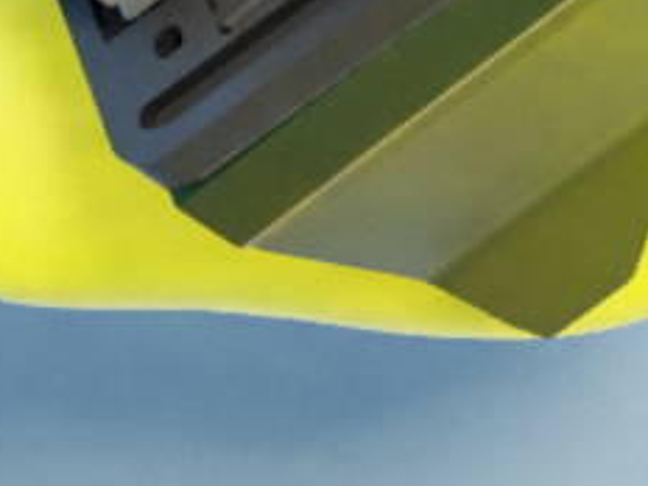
Which object has the greater depth, the point at (71, 219) or the point at (166, 417)?
Answer:
the point at (166, 417)
How far into the scene is the point at (582, 291), counting from the camera, in centimeters?
Answer:
43.3 centimeters
For my depth test, please say which of the point at (34, 286) and the point at (182, 43) is the farther object.
Answer:
the point at (34, 286)
depth of the point at (629, 37)
Use centimeters.
Answer:
38.4 centimeters
From this vantage point, how far off is the point at (194, 233), in centimeters?
Answer:
42.7 centimeters
Report the point-to-point distance between the point at (182, 43) and the point at (71, 219). Use centimeters.
Answer:
5.9 centimeters
How far would I have to move to get from the point at (194, 233) to the point at (166, 417) in a straight line, in centimeters?
Answer:
16.0 centimeters
Length of the straight line joining the point at (582, 291) and the point at (34, 286), in centimeters?
Answer:
5.8 centimeters
